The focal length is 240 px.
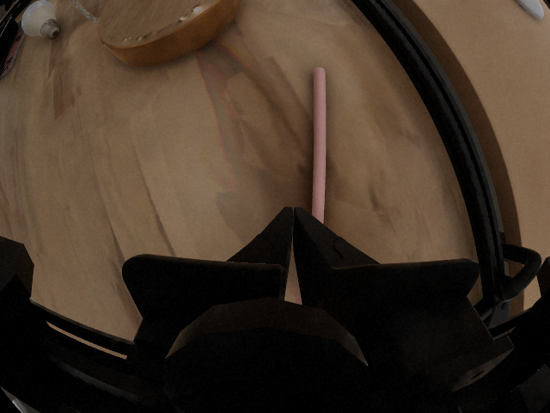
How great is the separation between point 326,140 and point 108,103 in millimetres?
194

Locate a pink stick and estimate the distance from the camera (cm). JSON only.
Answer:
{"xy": [320, 81], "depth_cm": 15.2}

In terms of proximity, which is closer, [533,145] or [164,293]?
[164,293]

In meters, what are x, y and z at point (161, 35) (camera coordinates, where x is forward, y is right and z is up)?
(0.127, -0.084, 0.126)

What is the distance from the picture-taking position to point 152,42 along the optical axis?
0.129m

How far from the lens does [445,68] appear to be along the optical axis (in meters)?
0.175

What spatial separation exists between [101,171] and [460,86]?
0.356 metres

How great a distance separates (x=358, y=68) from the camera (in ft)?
0.522

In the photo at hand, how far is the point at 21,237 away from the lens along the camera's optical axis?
167 millimetres

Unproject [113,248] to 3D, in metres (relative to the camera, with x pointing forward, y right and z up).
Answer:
(0.164, -0.137, -0.035)

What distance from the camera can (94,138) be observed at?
16.3cm

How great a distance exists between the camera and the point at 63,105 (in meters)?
0.164

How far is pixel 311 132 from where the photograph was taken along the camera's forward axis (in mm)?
161

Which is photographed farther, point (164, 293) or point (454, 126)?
point (454, 126)

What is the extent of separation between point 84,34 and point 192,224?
27.9cm

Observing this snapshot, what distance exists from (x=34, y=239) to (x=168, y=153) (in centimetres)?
20.9

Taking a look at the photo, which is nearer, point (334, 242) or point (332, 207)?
point (334, 242)

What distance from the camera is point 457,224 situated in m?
0.159
